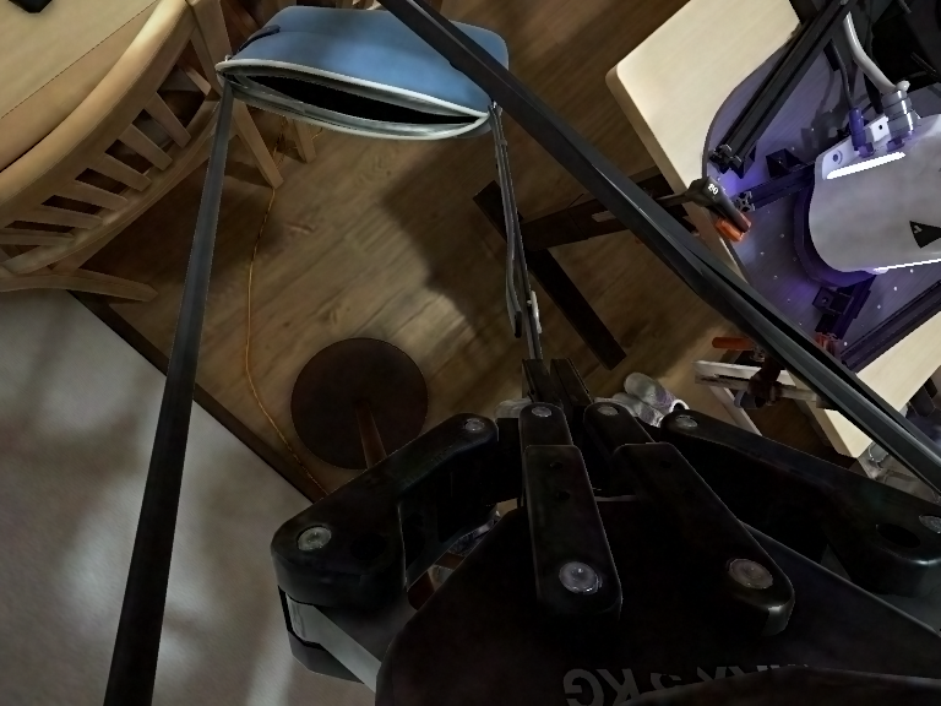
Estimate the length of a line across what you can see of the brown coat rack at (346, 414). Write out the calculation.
True size ≈ 39.2 cm
Edge pixels: (299, 438), (415, 364)
Apparent size = √((415 − 299)² + (438 − 364)²) = 138 px
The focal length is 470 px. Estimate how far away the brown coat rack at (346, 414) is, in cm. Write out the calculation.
Distance from the camera = focal length × true size ÷ apparent size = 470 × 39.2 ÷ 138 = 133.5 cm
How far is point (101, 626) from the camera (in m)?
0.512
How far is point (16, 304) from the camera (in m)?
0.878
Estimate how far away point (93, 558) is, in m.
0.574
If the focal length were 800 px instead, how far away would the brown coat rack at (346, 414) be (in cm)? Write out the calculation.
Distance from the camera = focal length × true size ÷ apparent size = 800 × 39.2 ÷ 138 = 227.2 cm
